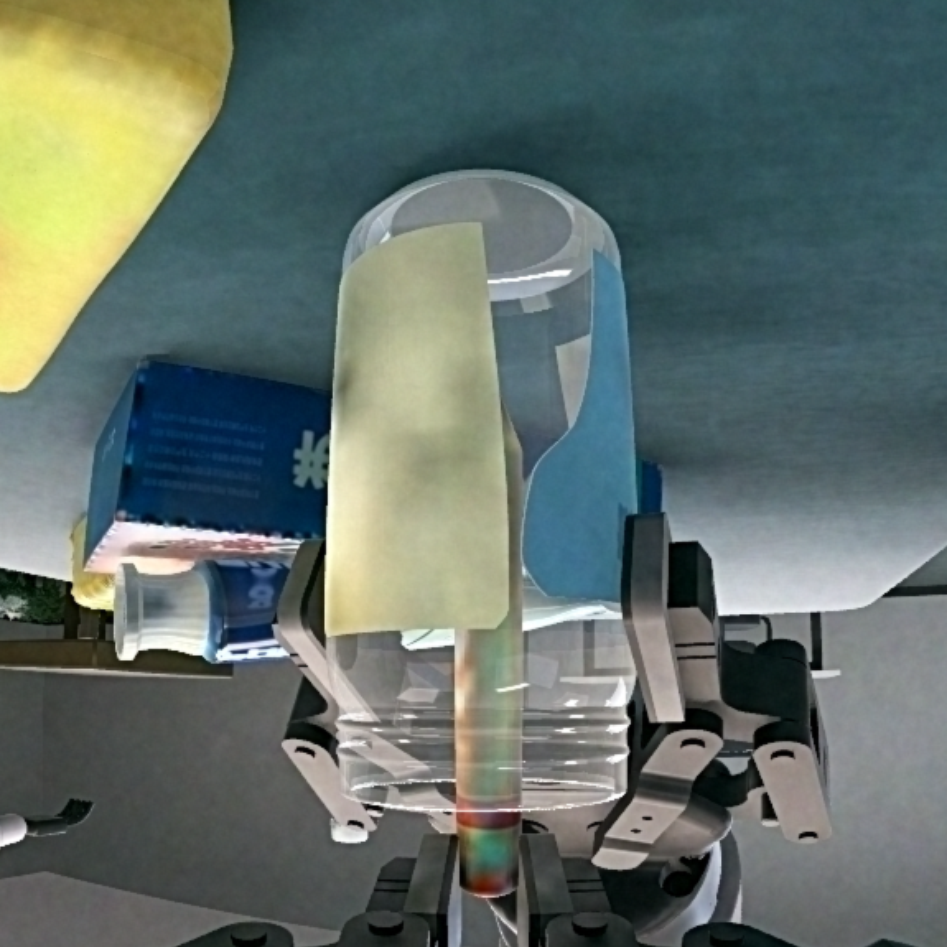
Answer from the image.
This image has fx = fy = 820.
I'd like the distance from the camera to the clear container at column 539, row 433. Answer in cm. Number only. 12.6
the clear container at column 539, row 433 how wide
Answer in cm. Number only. 5.3
